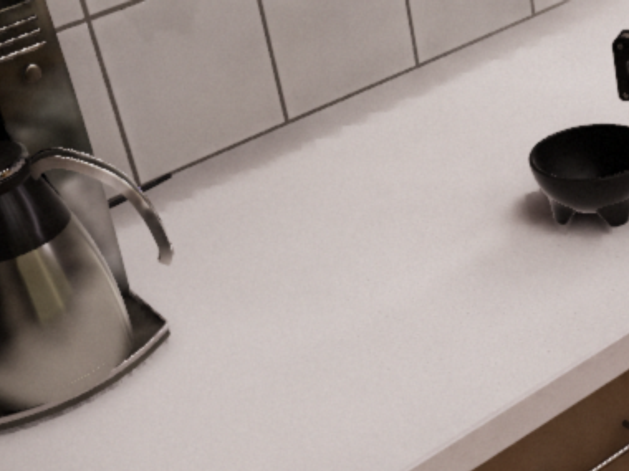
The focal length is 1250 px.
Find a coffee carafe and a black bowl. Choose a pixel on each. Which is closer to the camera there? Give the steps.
Coffee carafe: pixel (28, 326), depth: about 101.2 cm
Black bowl: pixel (578, 180), depth: about 114.5 cm
Comparison: 101.2 < 114.5
Closer: coffee carafe
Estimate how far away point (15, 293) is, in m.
1.002
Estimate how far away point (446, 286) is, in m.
1.142
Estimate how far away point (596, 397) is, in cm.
109.1
